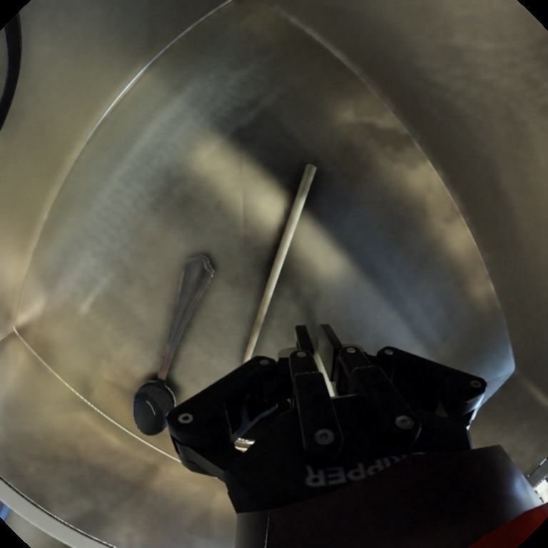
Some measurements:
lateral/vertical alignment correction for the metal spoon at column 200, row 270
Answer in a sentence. Slide 3 in to the left and 2 in up.
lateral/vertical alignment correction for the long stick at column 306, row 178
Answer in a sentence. Slide 0 in to the left and 4 in up.
